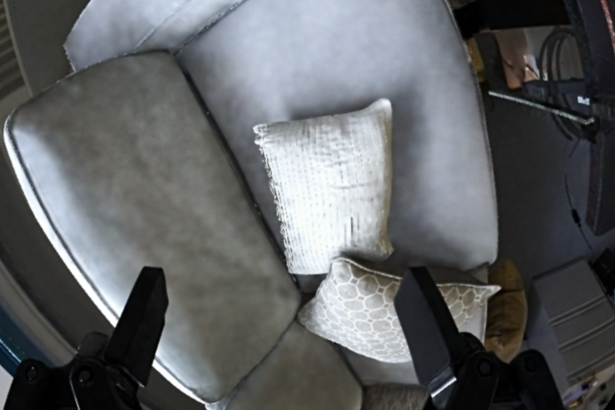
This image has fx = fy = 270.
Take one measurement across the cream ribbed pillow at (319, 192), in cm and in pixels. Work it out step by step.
True size ~ 24.4 cm
Edge pixels: (275, 202), (392, 177)
Size in pixels = sqrt((392 - 275)**2 + (202 - 177)**2) = 120 px
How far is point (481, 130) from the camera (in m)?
0.477
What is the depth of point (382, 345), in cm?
60.5
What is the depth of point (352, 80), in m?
0.495
